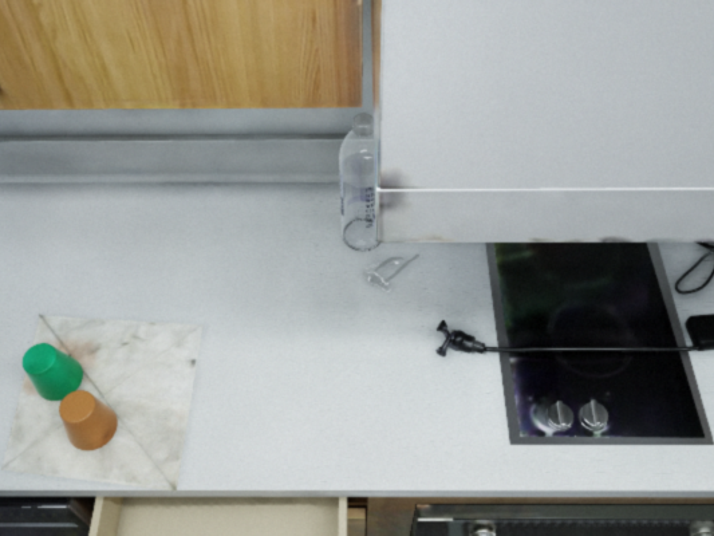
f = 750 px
Give the depth of the stove knob at 591,416 relative to the camera. Measure in cm.
=> 116.5 cm
depth from camera for the orange cup at 82,406
Measure in cm.
=> 110.8 cm
Tell me which of the green cup at 47,373 and the spot at 711,182 is more distant from the lens.
=> The green cup at 47,373
Tell me how far into the scene the off-white cloth at 117,365 sits, measured from the camera. Measure in cm.
=> 123.7 cm
Please report the distance between the lens and the spot at 448,418. Measure in cm.
=> 118.6 cm
How far is it from the off-white cloth at 117,365 over to the orange cup at 82,406? Measure in cm.
=> 13.6 cm
